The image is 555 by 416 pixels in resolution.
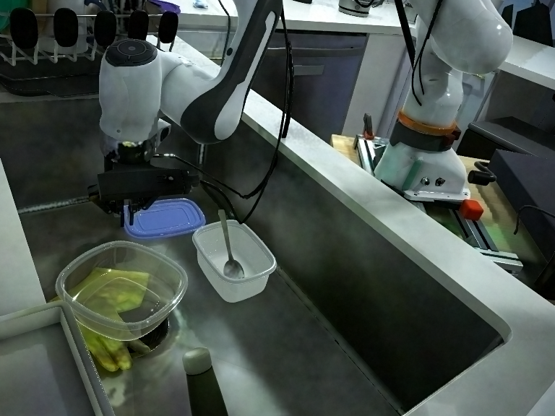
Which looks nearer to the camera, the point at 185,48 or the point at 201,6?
the point at 185,48

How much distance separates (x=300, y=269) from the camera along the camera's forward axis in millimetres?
749

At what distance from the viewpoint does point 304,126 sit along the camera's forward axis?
2069 millimetres

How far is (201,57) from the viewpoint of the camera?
1044mm

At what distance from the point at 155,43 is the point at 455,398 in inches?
40.27

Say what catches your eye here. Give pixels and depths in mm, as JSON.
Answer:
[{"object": "clear plastic container", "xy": [115, 287], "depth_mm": 687}, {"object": "dish rack", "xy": [74, 72], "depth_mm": 798}]

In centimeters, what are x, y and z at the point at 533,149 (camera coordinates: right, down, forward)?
(105.1, -23.9, 173.6)

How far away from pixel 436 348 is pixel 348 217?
210mm

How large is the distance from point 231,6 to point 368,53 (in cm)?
72.7

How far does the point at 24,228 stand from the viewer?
0.775 m

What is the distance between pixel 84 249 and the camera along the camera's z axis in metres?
0.762

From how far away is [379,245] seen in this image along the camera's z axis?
58.7cm

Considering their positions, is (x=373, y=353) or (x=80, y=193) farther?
(x=80, y=193)

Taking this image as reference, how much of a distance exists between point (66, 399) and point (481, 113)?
6.732ft

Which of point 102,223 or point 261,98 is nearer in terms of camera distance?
point 102,223

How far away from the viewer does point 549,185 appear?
1004mm

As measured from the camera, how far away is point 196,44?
152.4cm

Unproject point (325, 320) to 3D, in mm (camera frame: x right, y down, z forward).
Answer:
(81, 190, 714)
